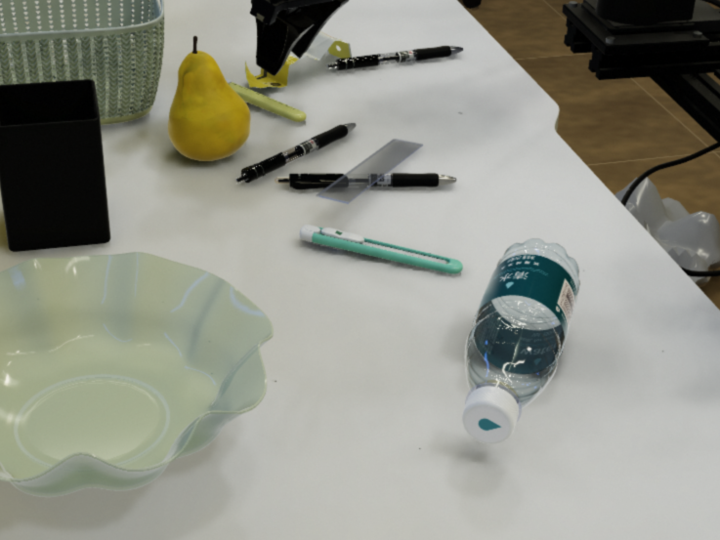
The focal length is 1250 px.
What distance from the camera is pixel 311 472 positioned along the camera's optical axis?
2.396 ft

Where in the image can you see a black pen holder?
(40, 158)

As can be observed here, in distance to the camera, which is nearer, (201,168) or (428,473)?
(428,473)

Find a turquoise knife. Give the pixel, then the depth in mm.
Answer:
(415,257), 922 mm

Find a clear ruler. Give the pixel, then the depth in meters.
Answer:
[394, 148], 1.082 meters

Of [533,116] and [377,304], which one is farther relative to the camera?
[533,116]

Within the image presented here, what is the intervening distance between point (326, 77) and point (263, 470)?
0.580 m

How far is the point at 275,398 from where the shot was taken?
0.788 metres

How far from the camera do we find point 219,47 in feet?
4.210

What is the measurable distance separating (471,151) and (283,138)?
0.165 m

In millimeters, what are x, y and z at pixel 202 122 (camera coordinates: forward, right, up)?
(1028, -129, 121)

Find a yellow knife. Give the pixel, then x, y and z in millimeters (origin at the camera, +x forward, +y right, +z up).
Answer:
(252, 98), at (1156, -99, 158)

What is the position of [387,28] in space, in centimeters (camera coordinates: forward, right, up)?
(134.1, 2.9, 25.8)

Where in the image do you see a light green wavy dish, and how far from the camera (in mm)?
[159, 352], 812 mm

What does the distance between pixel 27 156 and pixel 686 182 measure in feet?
6.622

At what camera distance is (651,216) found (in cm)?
233.6

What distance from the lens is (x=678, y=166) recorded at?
2741 millimetres

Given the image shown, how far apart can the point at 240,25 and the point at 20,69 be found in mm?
332

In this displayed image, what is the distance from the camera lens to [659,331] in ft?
2.835

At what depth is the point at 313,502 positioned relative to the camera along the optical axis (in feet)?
2.325

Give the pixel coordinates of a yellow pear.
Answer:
(200, 113)

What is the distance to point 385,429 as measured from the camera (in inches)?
30.15

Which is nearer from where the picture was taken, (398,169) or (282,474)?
(282,474)
